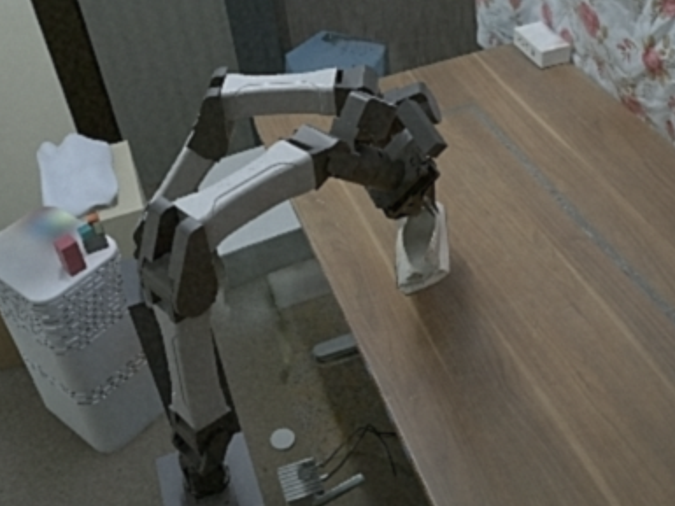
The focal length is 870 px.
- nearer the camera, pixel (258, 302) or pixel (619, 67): Pixel (619, 67).
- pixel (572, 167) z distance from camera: 1.76 m.
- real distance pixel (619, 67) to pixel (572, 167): 0.24 m.
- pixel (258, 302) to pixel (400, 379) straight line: 1.48 m.
